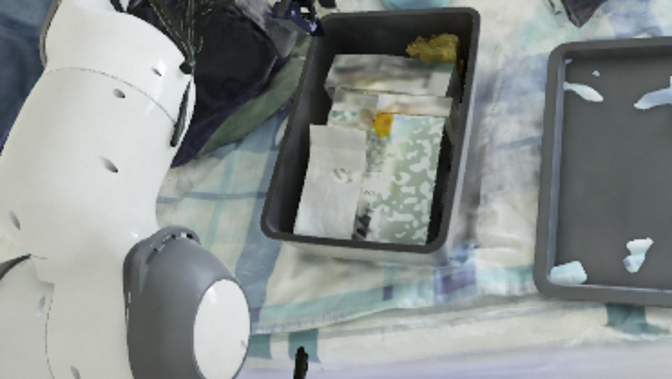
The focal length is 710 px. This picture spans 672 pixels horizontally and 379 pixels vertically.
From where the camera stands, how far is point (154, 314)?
0.442 metres

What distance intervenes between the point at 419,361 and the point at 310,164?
0.977ft

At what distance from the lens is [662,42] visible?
36.95 inches

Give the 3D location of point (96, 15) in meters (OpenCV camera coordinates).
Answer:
(-0.181, -0.132, 0.532)

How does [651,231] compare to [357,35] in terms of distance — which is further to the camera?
[357,35]

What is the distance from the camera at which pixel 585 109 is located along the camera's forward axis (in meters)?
0.950

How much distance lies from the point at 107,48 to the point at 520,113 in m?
0.650

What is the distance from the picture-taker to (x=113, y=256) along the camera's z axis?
0.462 meters

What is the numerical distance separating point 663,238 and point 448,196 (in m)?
0.259

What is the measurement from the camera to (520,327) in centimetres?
85.7

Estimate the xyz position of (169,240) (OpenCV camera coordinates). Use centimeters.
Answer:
(-11.2, 3.4, 47.7)

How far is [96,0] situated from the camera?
1.988 ft

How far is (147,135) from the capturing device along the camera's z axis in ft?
1.590

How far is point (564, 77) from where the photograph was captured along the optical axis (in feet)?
3.223

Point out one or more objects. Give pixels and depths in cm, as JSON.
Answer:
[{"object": "dark grey lid", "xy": [658, 180], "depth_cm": 87.3}, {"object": "yellow wrapper", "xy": [446, 55], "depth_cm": 98.2}, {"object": "magazine", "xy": [406, 156], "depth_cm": 94.0}, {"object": "rectangular box", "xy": [339, 75], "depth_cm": 102.1}, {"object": "leaflet", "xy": [366, 111], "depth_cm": 97.4}]

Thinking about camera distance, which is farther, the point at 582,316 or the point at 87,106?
the point at 582,316

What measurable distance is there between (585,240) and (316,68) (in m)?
0.448

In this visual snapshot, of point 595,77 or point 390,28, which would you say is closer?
point 595,77
